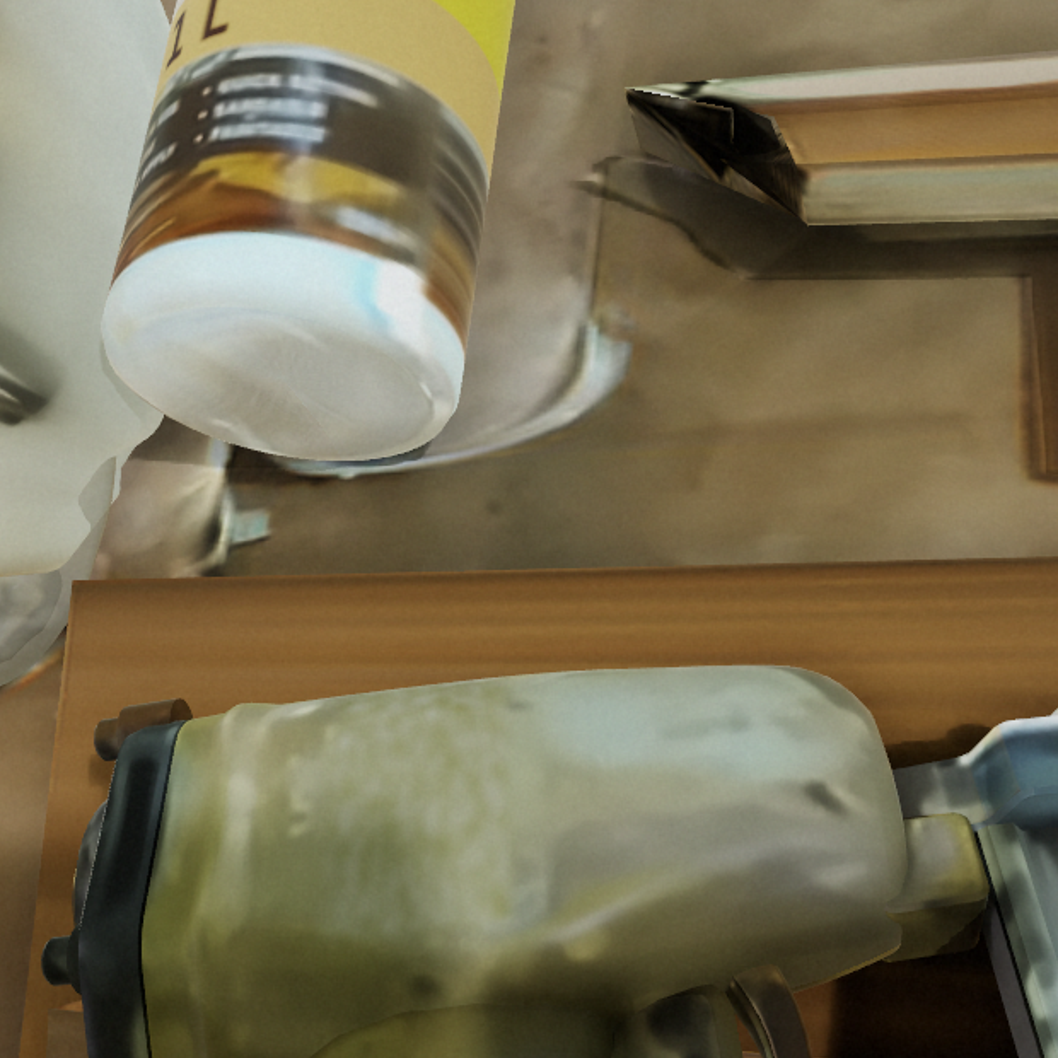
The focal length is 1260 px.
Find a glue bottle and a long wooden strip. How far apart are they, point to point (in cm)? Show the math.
Glue bottle: at (236, 251), depth ≈ 23.5 cm
Long wooden strip: at (917, 164), depth ≈ 24.0 cm
Offset across the image ≈ 13.0 cm
Depth offset = 24.0 - 23.5 = 0.5 cm
Straight-line distance = √(offset across the image² + depth offset²) = √(13.0² + 0.5²) = 13.0 cm
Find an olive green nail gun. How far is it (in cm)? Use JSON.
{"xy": [451, 990], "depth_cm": 16.7}
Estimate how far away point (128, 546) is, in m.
0.317
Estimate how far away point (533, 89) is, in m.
0.321
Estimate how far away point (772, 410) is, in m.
0.272
